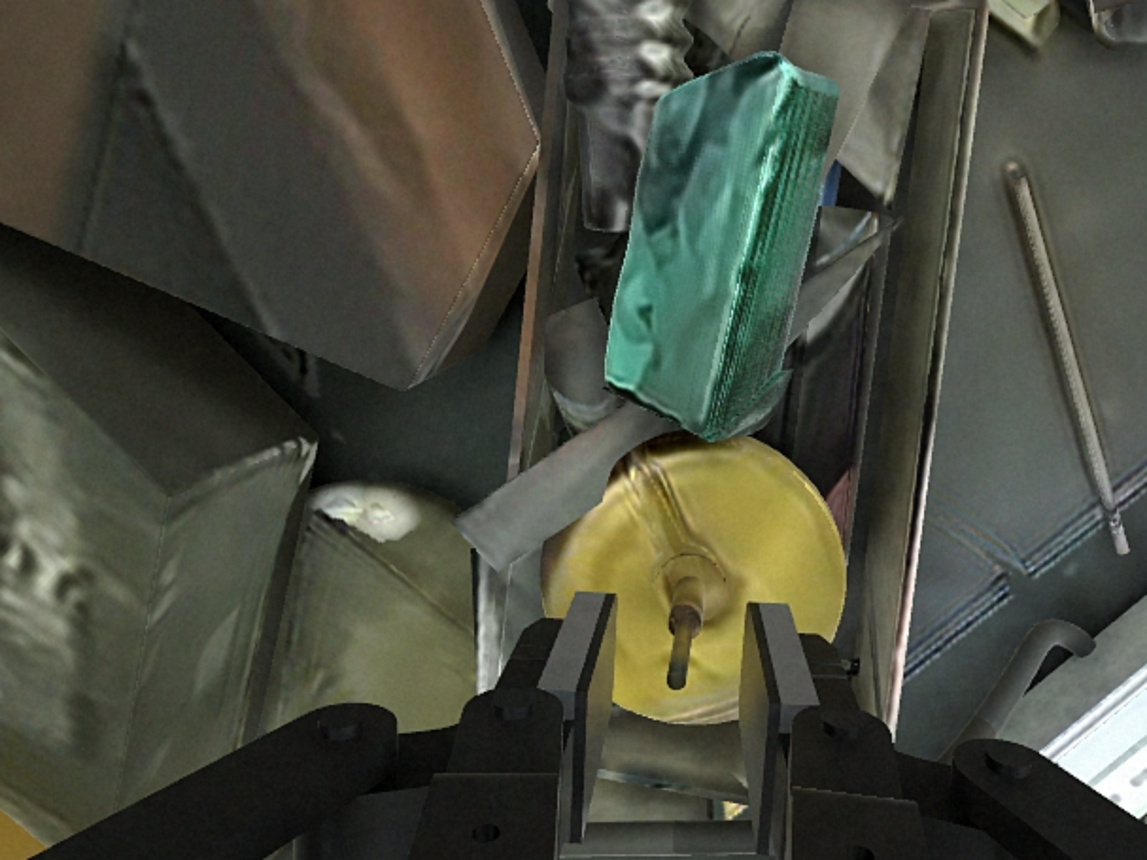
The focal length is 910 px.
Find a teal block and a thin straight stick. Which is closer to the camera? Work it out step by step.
Teal block: pixel (705, 135), depth ≈ 14.6 cm
Thin straight stick: pixel (1104, 494), depth ≈ 22.8 cm
Depths: 14.6 < 22.8
Answer: teal block
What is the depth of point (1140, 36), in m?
0.202
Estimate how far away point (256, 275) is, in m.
0.164
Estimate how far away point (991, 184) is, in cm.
21.6
